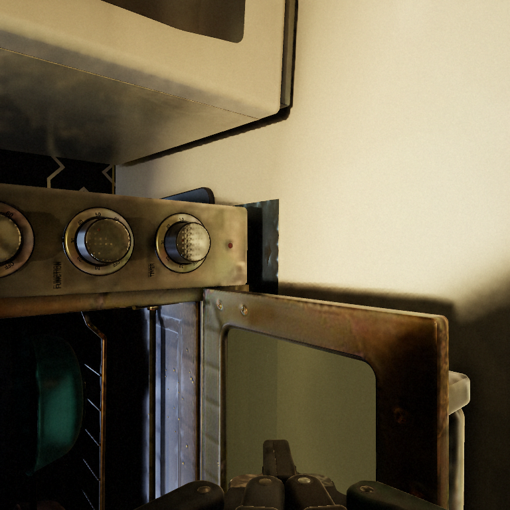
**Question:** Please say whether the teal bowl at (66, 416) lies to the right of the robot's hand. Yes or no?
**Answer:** No.

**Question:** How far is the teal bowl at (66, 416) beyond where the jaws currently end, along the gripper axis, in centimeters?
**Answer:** About 13.8 centimeters, forward only.

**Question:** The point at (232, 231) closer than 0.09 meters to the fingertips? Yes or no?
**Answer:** No.

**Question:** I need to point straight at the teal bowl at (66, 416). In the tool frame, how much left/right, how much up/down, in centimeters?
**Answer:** It's 15.5 centimeters to the left and 2.1 centimeters down.

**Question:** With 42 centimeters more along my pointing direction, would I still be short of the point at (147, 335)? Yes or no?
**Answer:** No.

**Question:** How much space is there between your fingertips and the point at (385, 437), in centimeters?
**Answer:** 6.1 centimeters away.

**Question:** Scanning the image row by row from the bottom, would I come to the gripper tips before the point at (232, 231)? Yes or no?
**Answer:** Yes.

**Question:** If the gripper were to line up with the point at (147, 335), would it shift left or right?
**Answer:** Confirmed: left.

